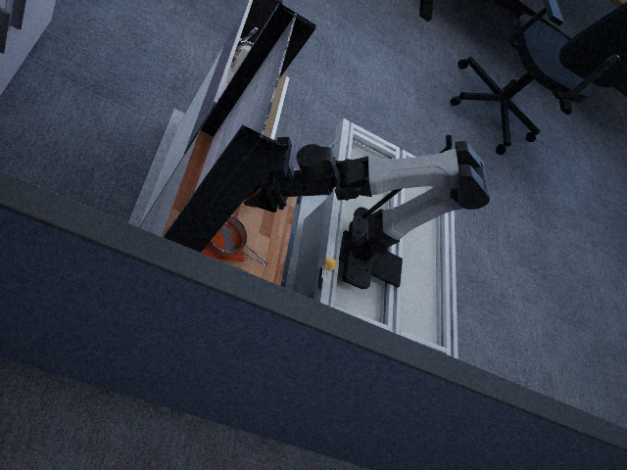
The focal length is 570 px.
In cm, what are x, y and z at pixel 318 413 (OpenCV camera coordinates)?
(1.4, 46.5, 148.4)

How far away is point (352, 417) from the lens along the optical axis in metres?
1.472

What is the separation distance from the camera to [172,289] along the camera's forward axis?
3.360 feet

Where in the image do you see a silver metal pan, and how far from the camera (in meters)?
[226, 237], 1.300 meters

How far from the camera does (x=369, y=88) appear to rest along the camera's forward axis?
2813 mm

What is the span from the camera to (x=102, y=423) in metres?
1.526

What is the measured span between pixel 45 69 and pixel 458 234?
1829mm

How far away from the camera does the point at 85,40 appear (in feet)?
6.745

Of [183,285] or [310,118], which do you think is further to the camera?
[310,118]

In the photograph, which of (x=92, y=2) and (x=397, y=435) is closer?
(x=397, y=435)

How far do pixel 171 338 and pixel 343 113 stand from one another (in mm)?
1674

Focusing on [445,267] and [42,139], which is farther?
[42,139]

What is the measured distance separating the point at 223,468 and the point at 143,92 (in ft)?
4.347

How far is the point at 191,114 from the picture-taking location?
5.950 ft

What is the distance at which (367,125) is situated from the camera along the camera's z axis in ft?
8.777

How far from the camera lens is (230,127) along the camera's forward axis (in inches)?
48.65

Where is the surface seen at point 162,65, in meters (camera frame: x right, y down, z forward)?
(-0.581, -0.653, 2.190)

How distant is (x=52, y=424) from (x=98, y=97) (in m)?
1.094
